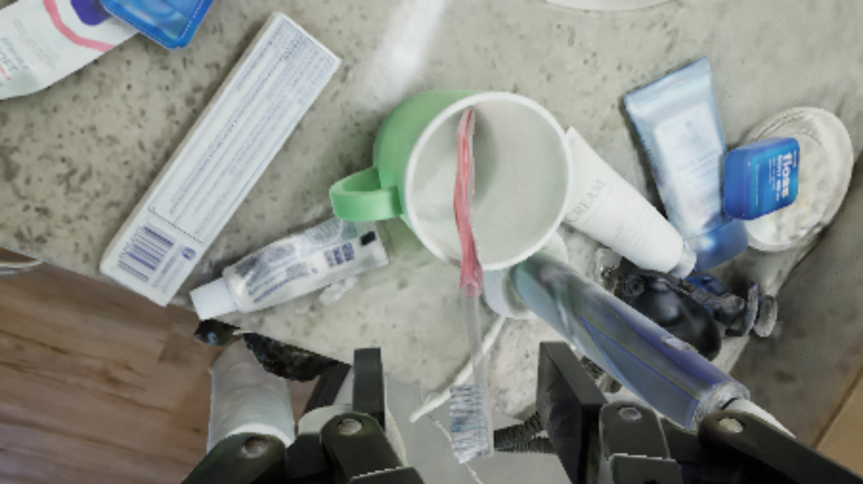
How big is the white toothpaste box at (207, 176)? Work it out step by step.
Actual size ≈ 14.3 cm
Edges: (128, 287), (309, 34)
Size in pixels = √((309 - 128)² + (287 - 34)²) = 311 px
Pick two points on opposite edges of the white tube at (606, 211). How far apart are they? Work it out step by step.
Actual size ≈ 3.5 cm
Edges: (586, 233), (631, 187)
Size in pixels = √((631 - 586)² + (233 - 187)²) = 64 px
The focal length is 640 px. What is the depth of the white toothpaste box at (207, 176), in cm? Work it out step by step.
Depth = focal length × actual size / size in pixels = 640 × 14.3 / 311 = 29.4 cm
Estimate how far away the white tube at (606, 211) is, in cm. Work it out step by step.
Depth = focal length × actual size / size in pixels = 640 × 3.5 / 64 = 35.0 cm
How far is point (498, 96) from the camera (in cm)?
25.8
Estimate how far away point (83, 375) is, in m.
1.191
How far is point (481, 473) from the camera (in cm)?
71.6
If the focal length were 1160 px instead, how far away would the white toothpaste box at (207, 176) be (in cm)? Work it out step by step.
Depth = focal length × actual size / size in pixels = 1160 × 14.3 / 311 = 53.3 cm
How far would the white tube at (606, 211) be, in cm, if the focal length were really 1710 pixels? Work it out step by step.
Depth = focal length × actual size / size in pixels = 1710 × 3.5 / 64 = 93.5 cm
